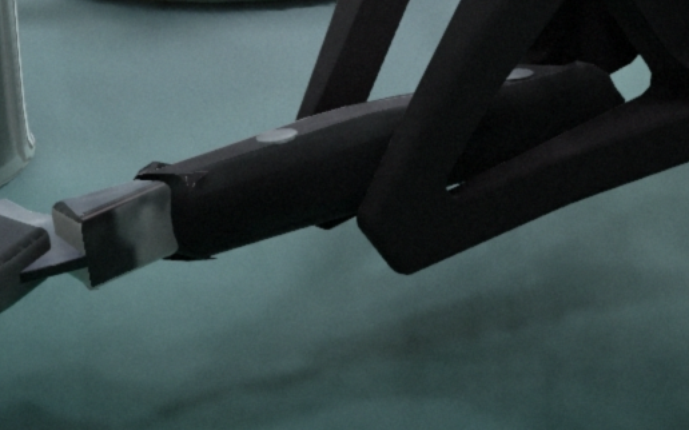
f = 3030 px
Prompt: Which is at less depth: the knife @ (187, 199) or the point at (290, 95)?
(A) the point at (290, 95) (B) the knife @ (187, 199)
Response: (B)

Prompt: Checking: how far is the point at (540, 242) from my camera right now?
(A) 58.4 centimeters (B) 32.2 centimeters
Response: (A)

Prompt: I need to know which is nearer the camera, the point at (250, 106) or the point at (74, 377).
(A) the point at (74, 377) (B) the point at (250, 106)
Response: (A)

